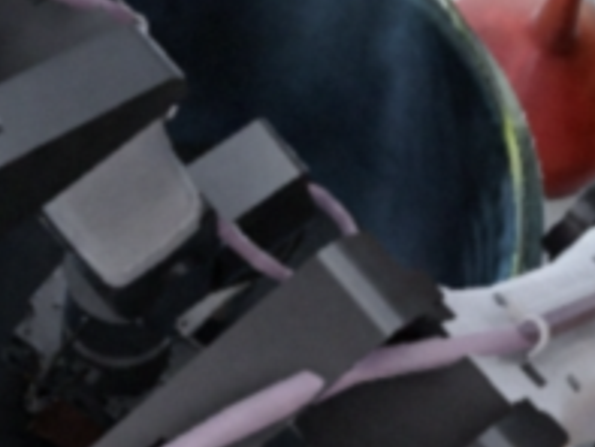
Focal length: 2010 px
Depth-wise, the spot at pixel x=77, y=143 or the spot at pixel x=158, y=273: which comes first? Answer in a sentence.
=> Of the spot at pixel x=77, y=143 and the spot at pixel x=158, y=273, the camera is closer to the spot at pixel x=77, y=143.
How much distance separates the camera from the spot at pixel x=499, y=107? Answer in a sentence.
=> Looking through the camera, the spot at pixel x=499, y=107 is about 101.2 centimetres away.
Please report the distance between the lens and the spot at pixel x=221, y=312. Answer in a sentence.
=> Relative to the camera, the spot at pixel x=221, y=312 sits at a depth of 109.6 centimetres.
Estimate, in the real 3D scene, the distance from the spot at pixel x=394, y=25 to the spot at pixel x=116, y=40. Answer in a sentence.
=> The segment joining the spot at pixel x=394, y=25 and the spot at pixel x=116, y=40 has a length of 40.0 centimetres.
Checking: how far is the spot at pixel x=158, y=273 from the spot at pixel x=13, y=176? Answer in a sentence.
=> As the crow flies, the spot at pixel x=158, y=273 to the spot at pixel x=13, y=176 is 23.7 centimetres.
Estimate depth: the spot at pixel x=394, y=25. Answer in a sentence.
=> In camera coordinates, the spot at pixel x=394, y=25 has a depth of 106.7 centimetres.
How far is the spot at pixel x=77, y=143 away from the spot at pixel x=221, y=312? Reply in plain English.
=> Straight-line distance, the spot at pixel x=77, y=143 to the spot at pixel x=221, y=312: 43.1 centimetres.
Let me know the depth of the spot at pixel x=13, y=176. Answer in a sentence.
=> By my estimate, the spot at pixel x=13, y=176 is 66.0 centimetres from the camera.
